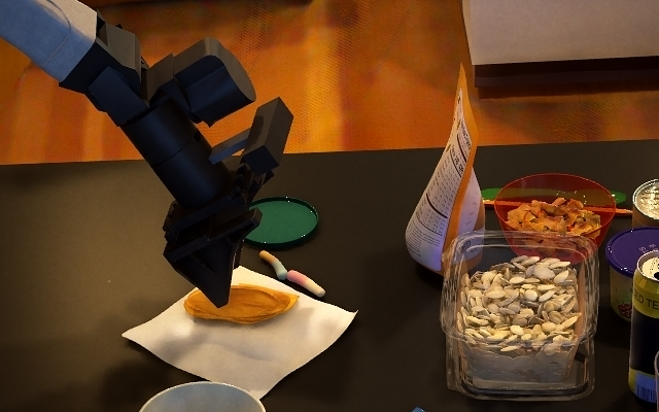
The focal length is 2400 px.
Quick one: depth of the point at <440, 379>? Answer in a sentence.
In this image, the depth of the point at <440, 379> is roughly 2.23 meters.
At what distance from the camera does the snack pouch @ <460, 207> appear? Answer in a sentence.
Seen from the camera, the snack pouch @ <460, 207> lies at a depth of 2.29 meters.
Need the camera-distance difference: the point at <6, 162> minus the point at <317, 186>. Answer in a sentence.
The distance from the camera to the point at <6, 162> exceeds that to the point at <317, 186> by 1.51 meters.
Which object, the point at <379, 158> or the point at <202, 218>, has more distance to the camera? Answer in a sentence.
Looking at the point at <379, 158> and the point at <202, 218>, the one further back is the point at <379, 158>.
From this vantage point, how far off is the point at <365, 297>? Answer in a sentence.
The camera sees the point at <365, 297> at a depth of 2.35 meters.
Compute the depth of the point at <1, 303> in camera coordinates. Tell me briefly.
The point at <1, 303> is at a depth of 2.36 meters.
